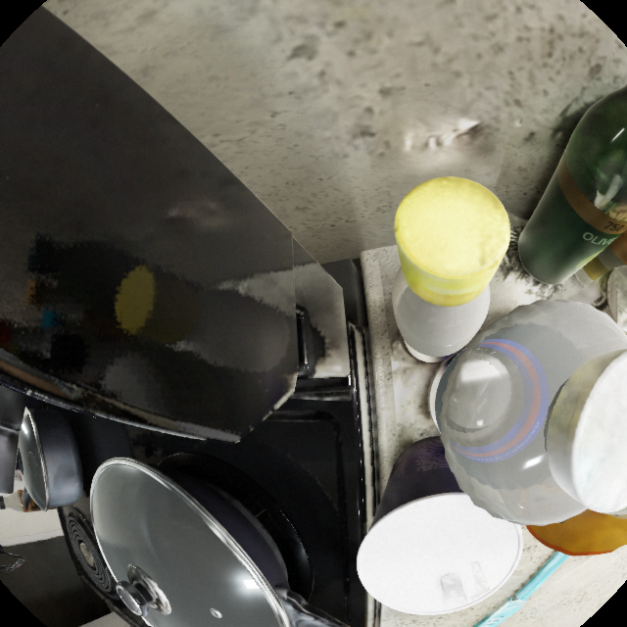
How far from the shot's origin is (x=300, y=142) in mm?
142

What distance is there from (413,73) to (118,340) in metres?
0.153

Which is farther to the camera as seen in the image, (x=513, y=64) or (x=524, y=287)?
(x=524, y=287)

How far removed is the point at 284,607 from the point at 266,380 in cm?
19.1

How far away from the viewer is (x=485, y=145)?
13.6 cm

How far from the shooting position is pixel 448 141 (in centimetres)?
13.8

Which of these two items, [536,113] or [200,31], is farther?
[536,113]

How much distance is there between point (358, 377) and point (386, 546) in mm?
125

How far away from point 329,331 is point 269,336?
0.247ft

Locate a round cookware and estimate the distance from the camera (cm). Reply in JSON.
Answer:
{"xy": [214, 583], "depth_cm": 12.8}

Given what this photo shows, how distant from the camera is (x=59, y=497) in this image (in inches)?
10.13

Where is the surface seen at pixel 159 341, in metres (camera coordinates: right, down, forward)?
(-0.031, 0.006, 0.051)

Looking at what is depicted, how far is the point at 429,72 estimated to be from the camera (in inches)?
3.62

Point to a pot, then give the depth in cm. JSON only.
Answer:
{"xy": [59, 446], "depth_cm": 29.1}

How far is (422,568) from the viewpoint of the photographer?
0.094m

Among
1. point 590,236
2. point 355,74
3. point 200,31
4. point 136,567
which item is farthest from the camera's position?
point 136,567

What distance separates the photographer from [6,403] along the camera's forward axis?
0.135 ft

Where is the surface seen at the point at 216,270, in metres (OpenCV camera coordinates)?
(-0.026, -0.011, 0.073)

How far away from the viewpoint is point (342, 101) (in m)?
0.114
